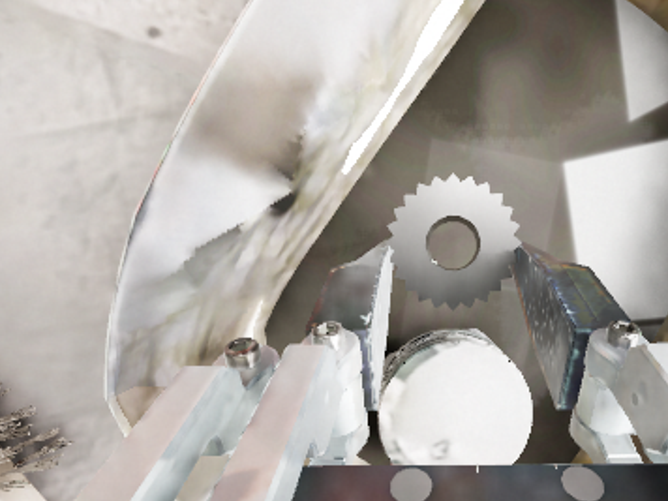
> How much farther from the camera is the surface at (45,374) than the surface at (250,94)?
about 11.5 cm
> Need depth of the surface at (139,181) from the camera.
about 23.2 cm
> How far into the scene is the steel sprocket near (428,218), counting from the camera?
about 12.1 cm
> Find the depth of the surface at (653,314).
about 17.9 cm
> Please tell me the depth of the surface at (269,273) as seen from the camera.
about 18.6 cm
